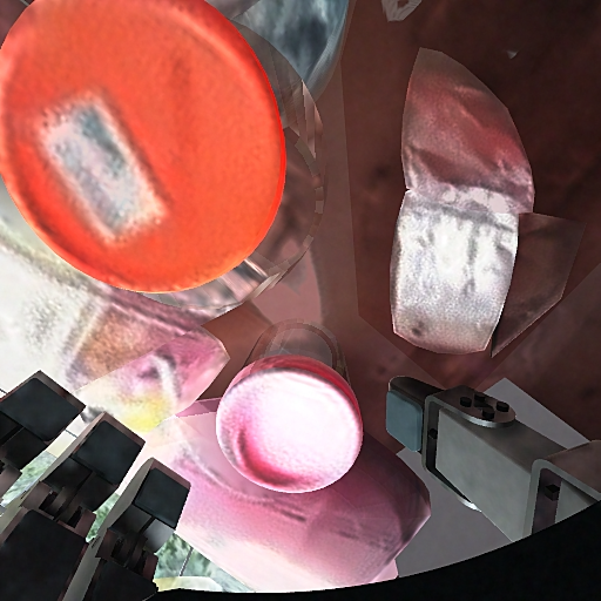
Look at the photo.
Prompt: Is the flat brown scrap at (535, 292) further away from the camera than the spot at (218, 132)?
Response: yes

Prompt: Depth reading at the crumpled packet at (486, 186)? In centimeters, please.
Response: 20.1 cm

Prompt: Please tell me the depth of the spot at (189, 420) as seen from the camera. In centimeters, please.
Response: 19.0 cm

Prompt: The spot at (269, 407) is how far from the crumpled packet at (486, 186)? In centimeters, please.
Response: 20.7 cm

Prompt: What's the straight distance from the spot at (229, 191) over to the flat brown scrap at (535, 292)? In centimeters, please.
Response: 24.5 cm

Prompt: the spot at (28, 135) further than 6.7 cm from cam
Response: yes

Prompt: Which is farther away in this picture, the spot at (229, 191) or the spot at (269, 407)?
Response: the spot at (269, 407)

Prompt: Using depth, how far is the spot at (28, 135) from the spot at (264, 15)? In centimeters, please.
Response: 11.2 cm

